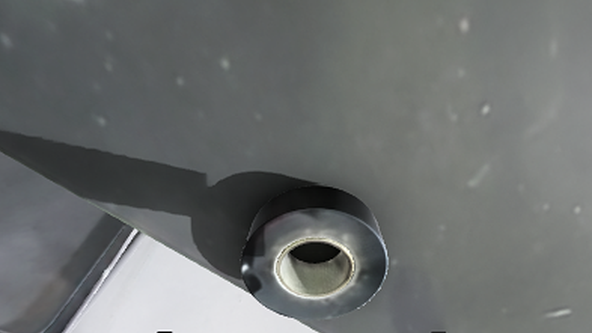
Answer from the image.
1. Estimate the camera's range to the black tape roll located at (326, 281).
roughly 173 millimetres
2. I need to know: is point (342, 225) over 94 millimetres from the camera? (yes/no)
yes
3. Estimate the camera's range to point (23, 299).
roughly 461 millimetres
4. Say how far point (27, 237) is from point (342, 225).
roughly 507 millimetres
